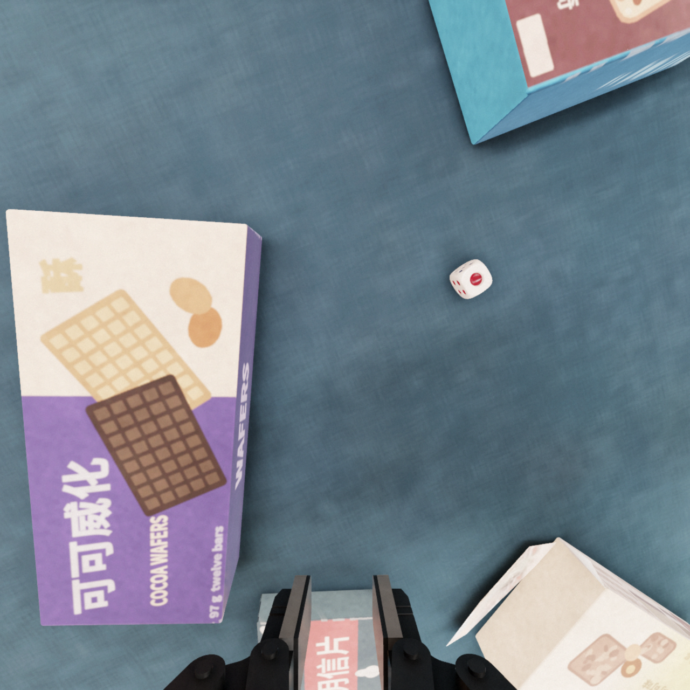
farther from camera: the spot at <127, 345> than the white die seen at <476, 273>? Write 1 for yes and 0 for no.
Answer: 0
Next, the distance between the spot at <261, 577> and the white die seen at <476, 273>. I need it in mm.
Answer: My estimate is 250 mm.
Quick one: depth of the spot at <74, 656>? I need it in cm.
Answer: Roughly 24.3 cm.
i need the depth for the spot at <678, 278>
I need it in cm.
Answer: Looks like 23.1 cm.
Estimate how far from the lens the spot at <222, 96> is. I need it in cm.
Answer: Around 18.9 cm.
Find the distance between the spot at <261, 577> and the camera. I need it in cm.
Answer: The spot at <261, 577> sits about 24.5 cm away.
